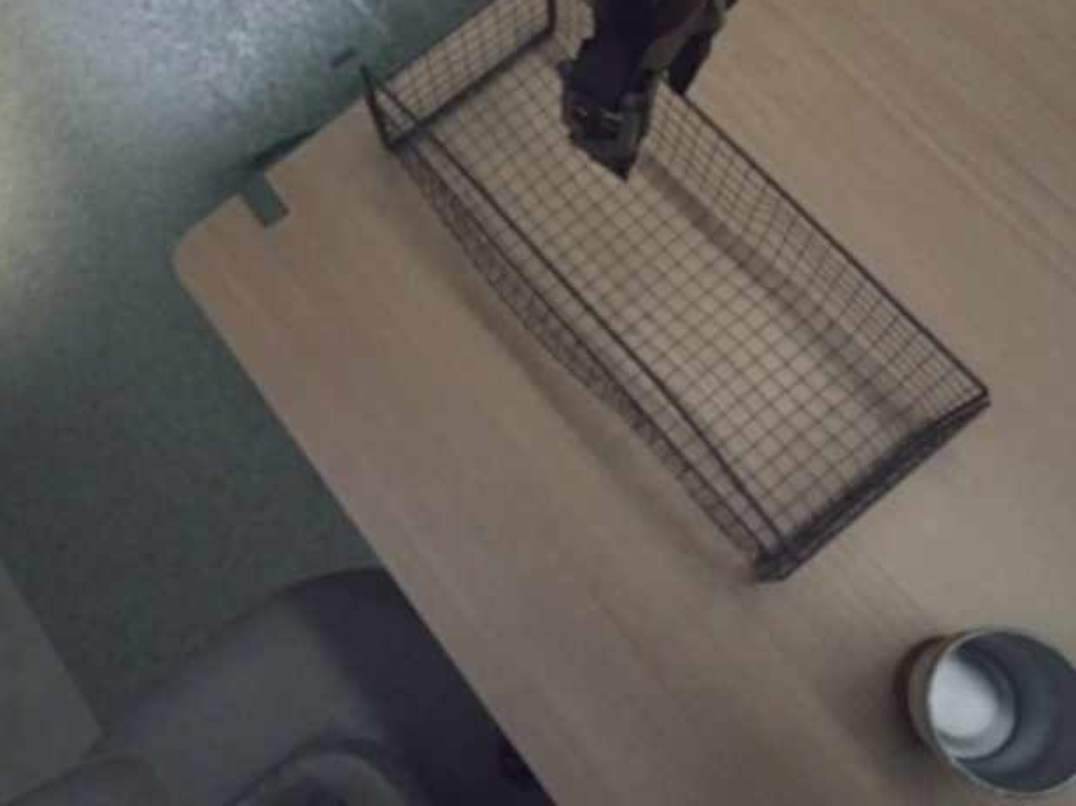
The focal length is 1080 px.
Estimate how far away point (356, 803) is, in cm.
92.7
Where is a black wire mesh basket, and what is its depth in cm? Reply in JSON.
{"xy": [377, 114], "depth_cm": 68.7}
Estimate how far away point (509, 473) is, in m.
0.67
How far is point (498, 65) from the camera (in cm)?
74.6
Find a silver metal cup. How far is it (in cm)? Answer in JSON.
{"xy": [968, 689], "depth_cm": 59.5}
